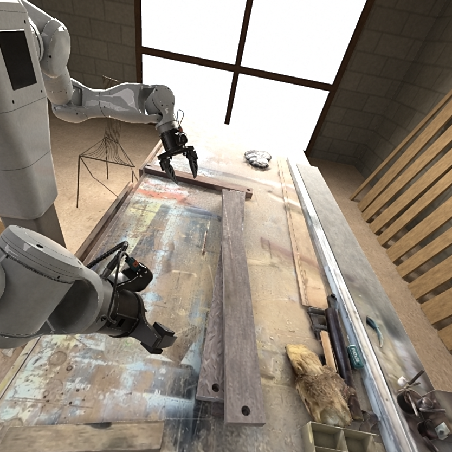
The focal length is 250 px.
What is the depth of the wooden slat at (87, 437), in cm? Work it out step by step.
Real size ≈ 25.6 cm
Opposite edges: (1, 441), (162, 435)
Size in the image = √((162 - 1)² + (441 - 435)²) = 161 px
Distance = focal length · real size / size in the image = 250 · 25.6 / 161 = 39.8 cm
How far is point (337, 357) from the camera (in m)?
0.602
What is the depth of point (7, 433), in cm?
41.7
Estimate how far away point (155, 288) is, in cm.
71.0
